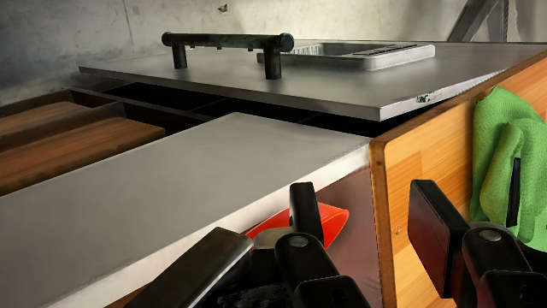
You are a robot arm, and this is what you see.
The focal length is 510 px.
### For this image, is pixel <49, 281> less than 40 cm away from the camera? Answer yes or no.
yes

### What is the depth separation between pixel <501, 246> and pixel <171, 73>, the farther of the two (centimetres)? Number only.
42.5

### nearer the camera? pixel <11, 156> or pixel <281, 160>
pixel <281, 160>

